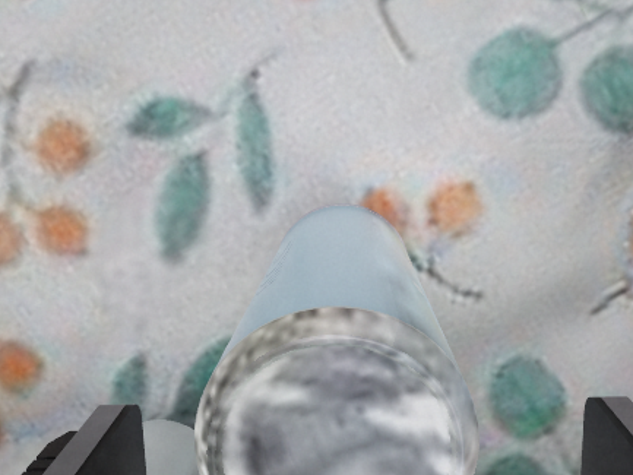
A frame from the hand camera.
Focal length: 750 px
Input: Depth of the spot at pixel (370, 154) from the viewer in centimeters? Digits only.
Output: 27.7
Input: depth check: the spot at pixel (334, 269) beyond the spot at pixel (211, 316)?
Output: no
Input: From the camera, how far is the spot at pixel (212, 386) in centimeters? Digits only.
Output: 14.0
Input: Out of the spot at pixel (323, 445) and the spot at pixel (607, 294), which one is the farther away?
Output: spot at pixel (607, 294)
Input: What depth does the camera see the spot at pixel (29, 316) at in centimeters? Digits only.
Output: 29.4
